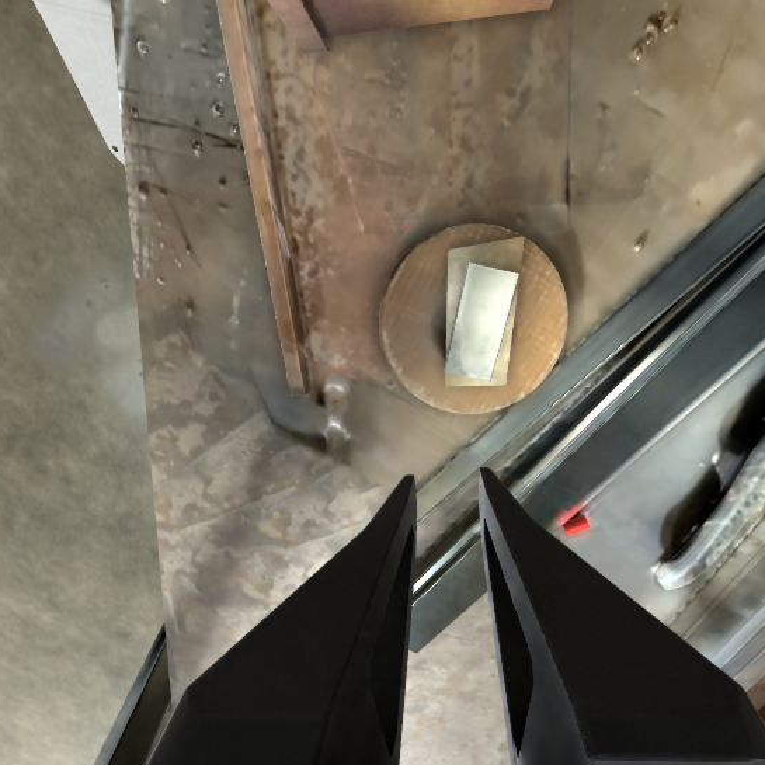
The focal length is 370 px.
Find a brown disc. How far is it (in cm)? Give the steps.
Pixel: (416, 299)
Edges: (473, 223), (473, 414)
Span in the image = 414 - 223 = 191 px
True span ≈ 14.3 cm
Distance = focal length * true span / span in the image = 370 * 14.3 / 191 = 27.7 cm
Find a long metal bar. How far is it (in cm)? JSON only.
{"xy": [762, 654], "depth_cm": 38.8}
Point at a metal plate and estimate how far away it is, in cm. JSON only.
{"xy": [504, 251], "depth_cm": 25.6}
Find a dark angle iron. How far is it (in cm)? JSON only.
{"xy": [657, 289], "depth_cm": 26.9}
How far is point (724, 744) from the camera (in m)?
0.035
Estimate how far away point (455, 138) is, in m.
0.247
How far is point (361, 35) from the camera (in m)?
0.229
